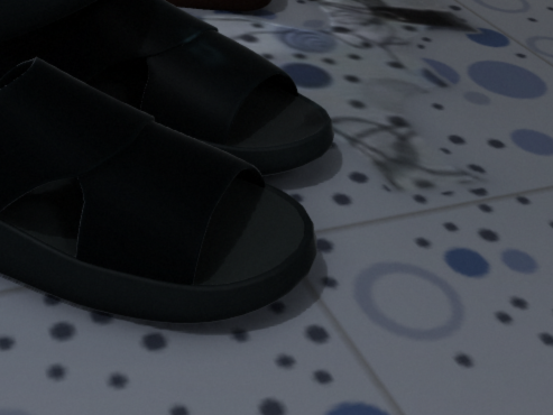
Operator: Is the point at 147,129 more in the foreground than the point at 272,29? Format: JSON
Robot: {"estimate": true}
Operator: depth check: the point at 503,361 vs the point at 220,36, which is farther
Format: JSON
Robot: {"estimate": "point at 220,36"}
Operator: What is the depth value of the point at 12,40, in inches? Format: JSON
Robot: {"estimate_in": 17.9}
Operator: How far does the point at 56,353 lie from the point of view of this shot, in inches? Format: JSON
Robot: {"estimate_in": 12.9}
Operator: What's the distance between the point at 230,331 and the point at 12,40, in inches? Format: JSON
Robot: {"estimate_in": 8.8}
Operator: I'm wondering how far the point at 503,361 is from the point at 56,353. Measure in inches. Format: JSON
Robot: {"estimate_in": 7.7}
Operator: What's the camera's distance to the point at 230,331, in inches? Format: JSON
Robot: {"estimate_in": 14.0}
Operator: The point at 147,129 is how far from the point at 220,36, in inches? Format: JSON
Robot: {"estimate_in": 4.9}
